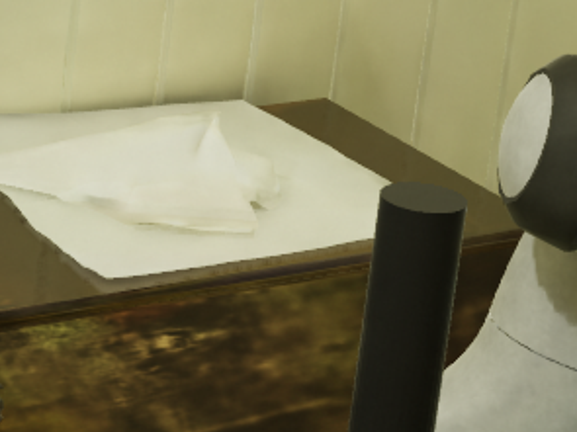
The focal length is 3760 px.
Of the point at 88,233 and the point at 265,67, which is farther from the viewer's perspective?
the point at 265,67

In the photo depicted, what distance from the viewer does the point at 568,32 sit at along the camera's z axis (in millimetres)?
3021

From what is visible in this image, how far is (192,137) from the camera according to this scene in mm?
2626

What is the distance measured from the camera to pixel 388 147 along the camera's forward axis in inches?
108.72

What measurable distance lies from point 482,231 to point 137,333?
1.045ft

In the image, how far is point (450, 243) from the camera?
1.352m

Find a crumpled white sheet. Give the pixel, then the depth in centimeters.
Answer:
(139, 188), 257.9 centimeters

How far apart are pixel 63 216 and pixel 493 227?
0.310m

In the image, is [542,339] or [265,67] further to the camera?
[265,67]

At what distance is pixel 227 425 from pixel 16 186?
0.262m

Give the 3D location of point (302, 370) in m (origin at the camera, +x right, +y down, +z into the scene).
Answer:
(0.009, 0.102, 2.474)

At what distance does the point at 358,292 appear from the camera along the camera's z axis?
2.526 meters

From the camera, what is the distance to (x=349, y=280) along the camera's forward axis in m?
2.526

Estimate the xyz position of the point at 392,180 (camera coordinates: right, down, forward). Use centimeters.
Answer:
(7.4, -2.5, 269.7)

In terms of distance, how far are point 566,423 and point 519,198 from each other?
0.165 m

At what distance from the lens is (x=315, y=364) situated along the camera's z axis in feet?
8.143

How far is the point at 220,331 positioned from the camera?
8.045 feet

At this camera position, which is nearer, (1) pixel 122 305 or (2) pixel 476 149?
(1) pixel 122 305
